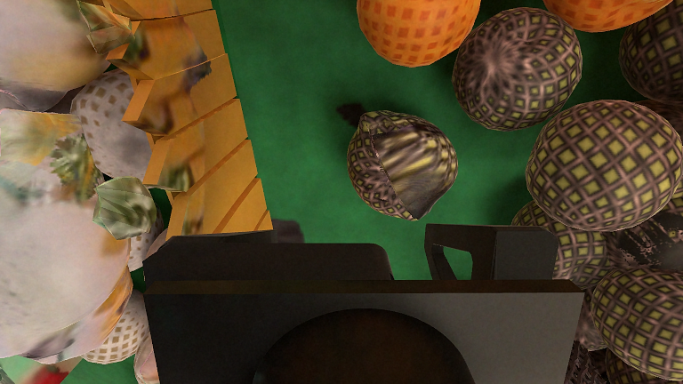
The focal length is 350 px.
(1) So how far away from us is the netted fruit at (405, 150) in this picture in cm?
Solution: 22.1 centimetres
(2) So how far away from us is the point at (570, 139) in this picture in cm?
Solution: 18.2 centimetres
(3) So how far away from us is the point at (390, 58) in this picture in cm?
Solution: 20.8 centimetres
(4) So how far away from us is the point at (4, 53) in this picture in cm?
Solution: 18.2 centimetres
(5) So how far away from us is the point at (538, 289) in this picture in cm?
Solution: 8.3 centimetres
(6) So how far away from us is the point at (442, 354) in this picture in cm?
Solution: 7.6 centimetres
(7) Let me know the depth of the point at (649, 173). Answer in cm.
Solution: 16.7 centimetres
